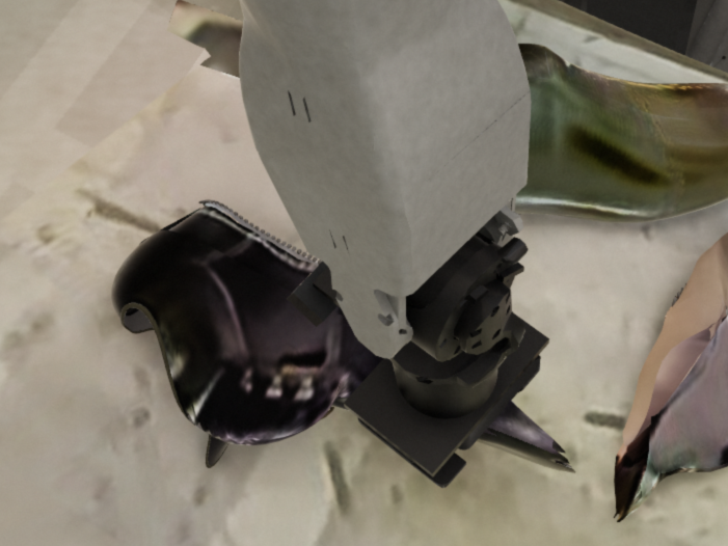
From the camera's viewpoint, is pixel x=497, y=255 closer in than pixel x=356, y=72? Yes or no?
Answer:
No.
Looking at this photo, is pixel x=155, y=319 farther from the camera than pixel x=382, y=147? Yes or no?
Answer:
Yes.
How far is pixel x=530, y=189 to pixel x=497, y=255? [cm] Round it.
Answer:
Around 28 centimeters.
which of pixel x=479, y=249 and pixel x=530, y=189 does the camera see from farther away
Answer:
Pixel x=530, y=189.
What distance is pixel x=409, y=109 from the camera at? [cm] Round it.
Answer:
Around 55 centimeters.
